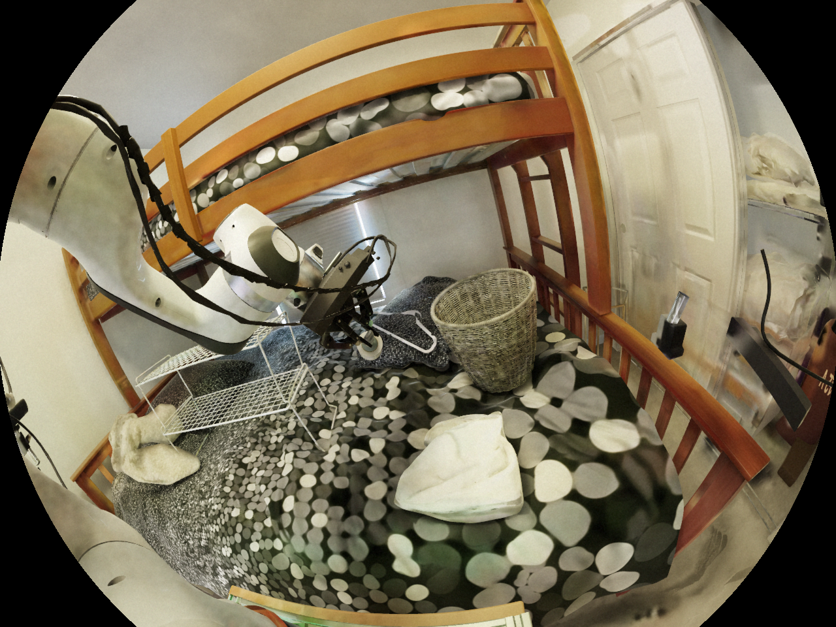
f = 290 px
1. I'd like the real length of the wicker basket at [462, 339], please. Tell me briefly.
I'd say 34.4 cm.
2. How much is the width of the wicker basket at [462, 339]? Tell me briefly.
24.4 cm or so.
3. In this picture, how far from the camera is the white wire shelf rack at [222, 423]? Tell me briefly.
Roughly 65.4 cm from the viewpoint.
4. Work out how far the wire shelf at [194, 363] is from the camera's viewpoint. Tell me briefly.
Around 59.9 cm.
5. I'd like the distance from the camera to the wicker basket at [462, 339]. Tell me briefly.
Looks like 65.9 cm.
